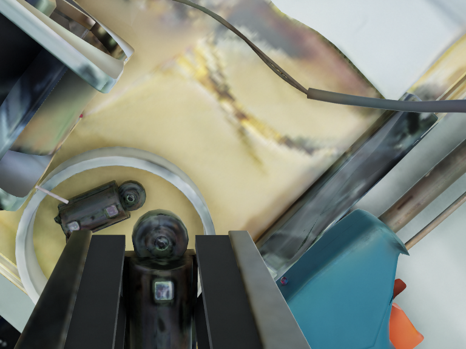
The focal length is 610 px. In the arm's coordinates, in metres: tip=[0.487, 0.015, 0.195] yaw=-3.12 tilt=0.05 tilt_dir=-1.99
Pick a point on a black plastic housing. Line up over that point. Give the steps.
Black plastic housing: at (107, 200)
Where the gripper would land: (152, 165)
Gap right in the image ≈ -0.018 m
Gap up in the image ≈ -0.017 m
Image right, in the arm's axes = (cos(yaw), sin(yaw)) = (cos(-3.12), sin(-3.12)) = (-1.000, -0.022)
Image up, in the arm's axes = (-sin(yaw), cos(yaw)) = (0.022, -1.000)
Move = gap right × image right + gap up × image up = -0.018 × (-1.000, -0.022) + (-0.017) × (0.022, -1.000) = (0.018, 0.017) m
Goal = tip + move = (0.487, 0.015) + (0.018, 0.017) = (0.505, 0.032) m
Length of the move = √(0.018² + 0.017²) = 0.025 m
Lined up already (within 0.02 m)? 0.025 ≥ 0.02, so no
